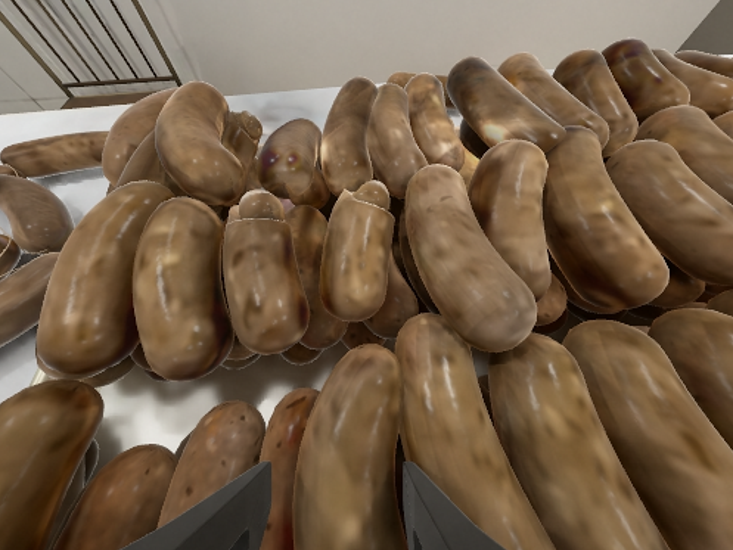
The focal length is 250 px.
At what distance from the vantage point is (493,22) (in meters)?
1.030

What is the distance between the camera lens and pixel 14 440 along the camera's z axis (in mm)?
75

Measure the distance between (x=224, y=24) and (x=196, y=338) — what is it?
1.397 meters

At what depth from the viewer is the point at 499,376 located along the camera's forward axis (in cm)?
9.7

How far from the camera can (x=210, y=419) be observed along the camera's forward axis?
103mm

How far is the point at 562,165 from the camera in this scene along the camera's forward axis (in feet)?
0.422

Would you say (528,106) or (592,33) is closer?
(528,106)

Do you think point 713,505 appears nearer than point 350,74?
Yes

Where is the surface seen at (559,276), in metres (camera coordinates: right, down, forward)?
(0.110, 0.001, 0.143)

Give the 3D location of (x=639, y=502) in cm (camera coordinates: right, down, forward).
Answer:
(8.0, 6.7, 7.3)

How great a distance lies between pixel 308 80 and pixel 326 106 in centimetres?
106.9

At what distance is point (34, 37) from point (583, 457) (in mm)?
1846

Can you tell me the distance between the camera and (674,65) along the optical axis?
7.50 inches

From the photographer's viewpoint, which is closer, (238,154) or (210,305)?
(210,305)

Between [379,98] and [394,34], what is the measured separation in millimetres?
1230

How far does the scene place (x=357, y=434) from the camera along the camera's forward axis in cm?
7.6

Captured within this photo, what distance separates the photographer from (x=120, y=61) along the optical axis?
3.278 ft
